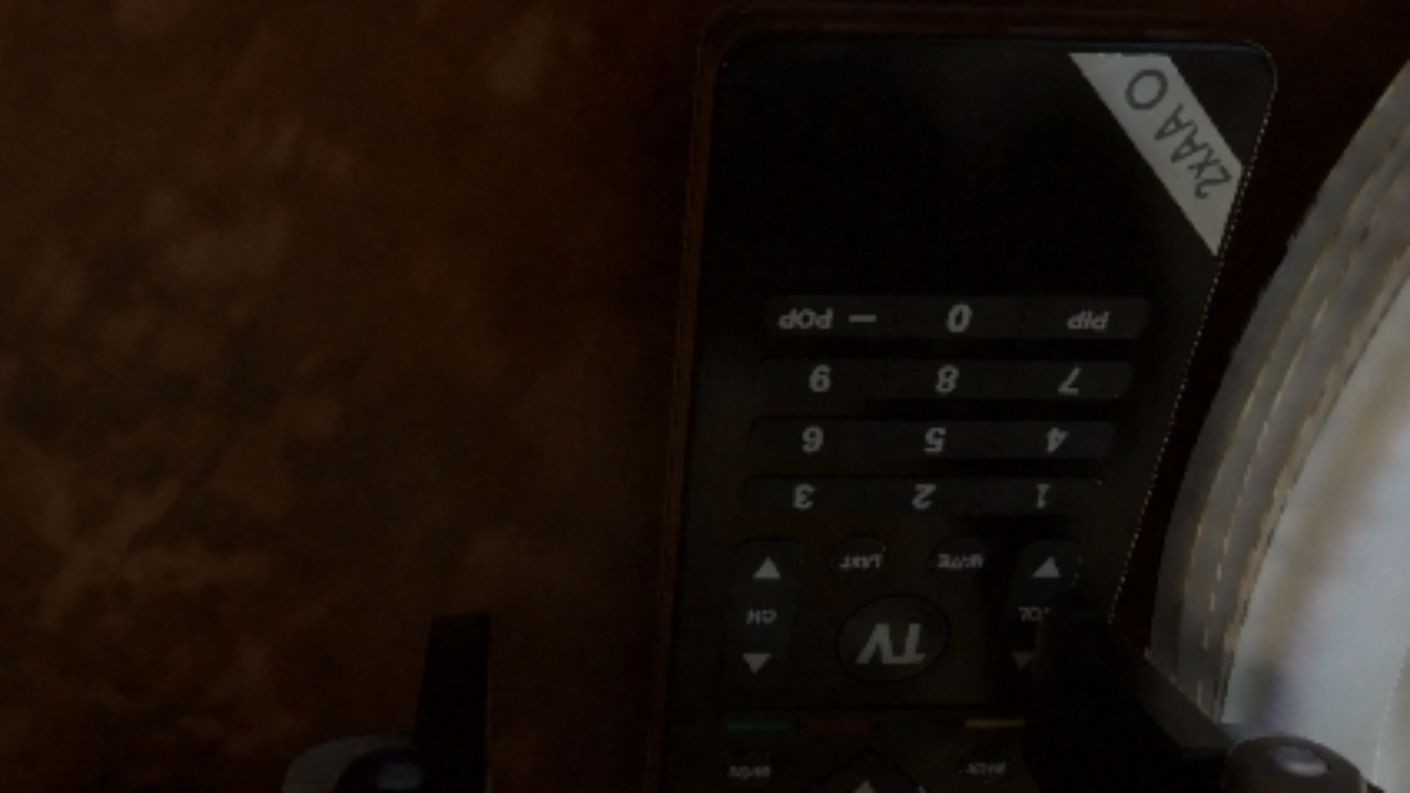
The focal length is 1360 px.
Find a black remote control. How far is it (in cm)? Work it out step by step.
Pixel: (864, 569)
Edge pixels: (667, 466), (1147, 501)
Apparent span = sqrt((1147 - 667)^2 + (501 - 466)^2) = 481 px
Physical span: about 5.6 cm
Distance from the camera = focal length * physical span / apparent span = 1360 * 5.6 / 481 = 15.8 cm
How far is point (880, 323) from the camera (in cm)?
14.2
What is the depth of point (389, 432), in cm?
17.7
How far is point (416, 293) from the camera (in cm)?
16.6
